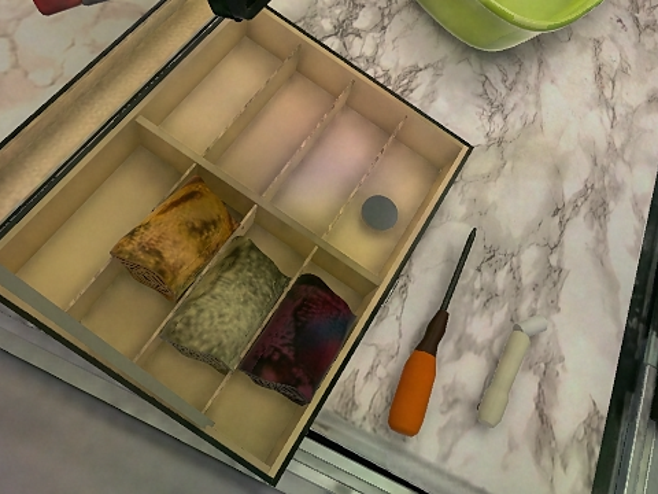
### What's the 3D distance the rolled golden-orange patterned tie near (173, 260) to the rolled grey-green tie near (254, 290) in centimeters?
5.9

### For my depth test, please say which of the rolled grey-green tie near (254, 290) and point (250, 162) is the farther object.
point (250, 162)

### Range to the rolled golden-orange patterned tie near (173, 260) in centimeters?
35.0

